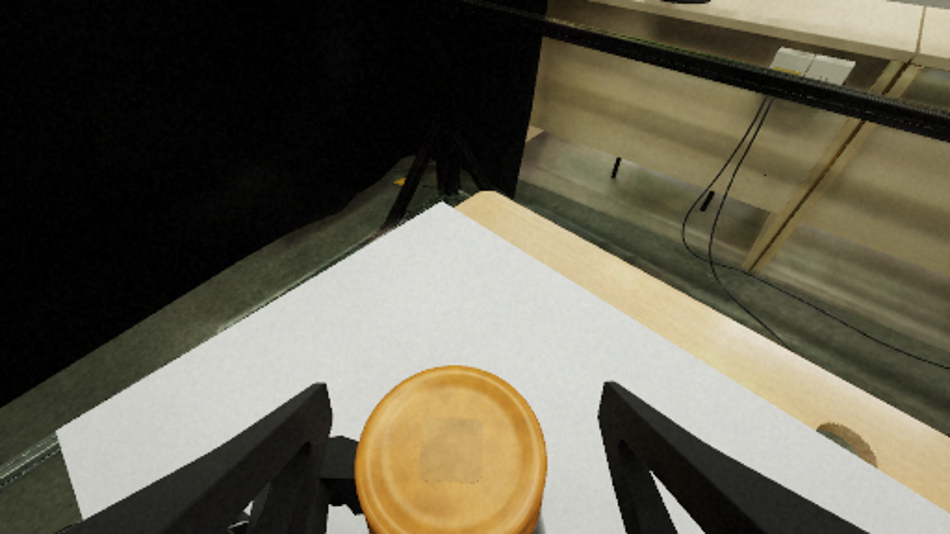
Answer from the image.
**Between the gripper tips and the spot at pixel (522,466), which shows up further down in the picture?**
the spot at pixel (522,466)

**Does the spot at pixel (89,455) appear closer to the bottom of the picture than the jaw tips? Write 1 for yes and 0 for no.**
1

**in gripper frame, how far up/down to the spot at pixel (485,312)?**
down: 0.169 m

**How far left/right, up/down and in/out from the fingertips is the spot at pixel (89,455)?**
left: 0.336 m, down: 0.219 m and forward: 0.161 m

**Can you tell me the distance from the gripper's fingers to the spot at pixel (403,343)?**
roughly 0.333 m

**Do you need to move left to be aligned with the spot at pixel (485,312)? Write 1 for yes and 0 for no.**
0

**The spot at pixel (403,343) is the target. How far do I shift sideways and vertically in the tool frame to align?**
left: 0.072 m and down: 0.183 m

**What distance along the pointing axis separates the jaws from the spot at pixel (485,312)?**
roughly 0.310 m

